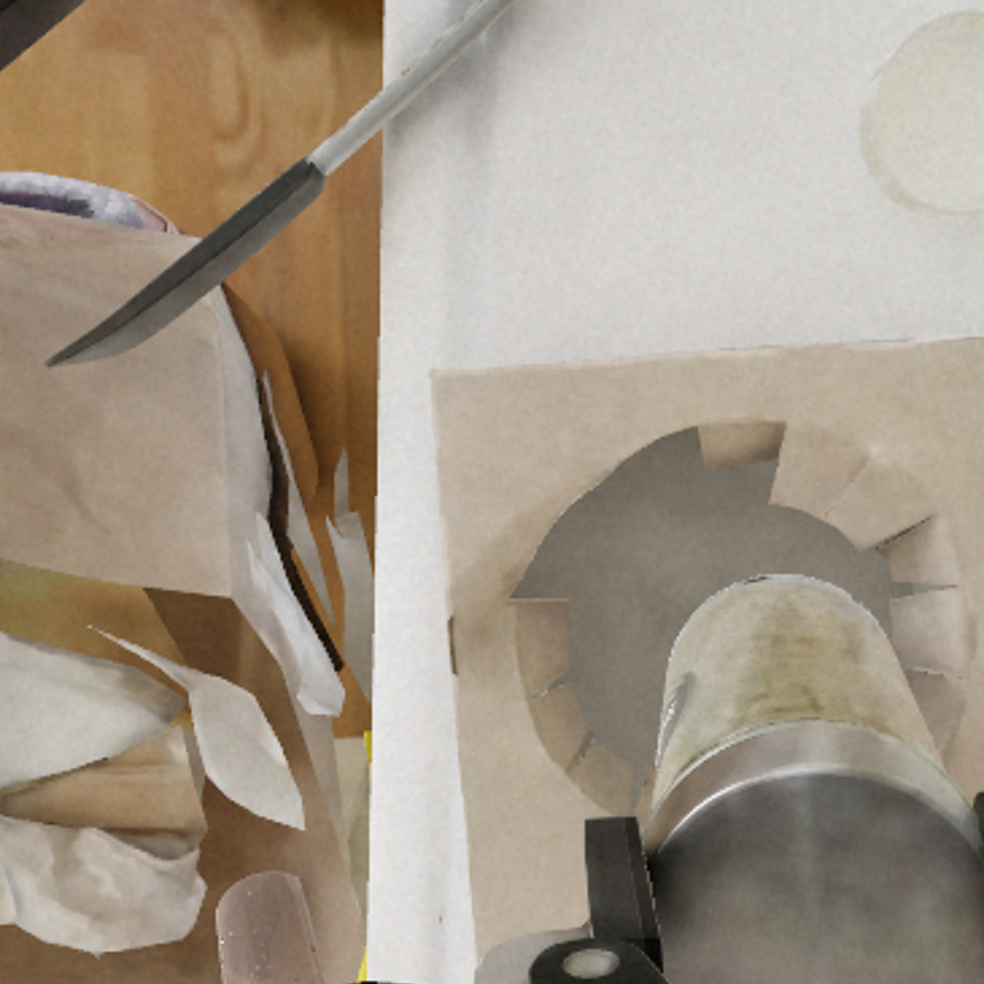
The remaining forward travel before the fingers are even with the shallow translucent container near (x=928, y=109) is 147 millimeters.
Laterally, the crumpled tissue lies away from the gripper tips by 239 millimeters left.
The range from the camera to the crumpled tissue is 521 millimeters.
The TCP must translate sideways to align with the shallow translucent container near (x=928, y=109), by 55 millimeters right.
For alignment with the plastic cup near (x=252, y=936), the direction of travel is left.
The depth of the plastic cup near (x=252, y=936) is 527 millimeters.
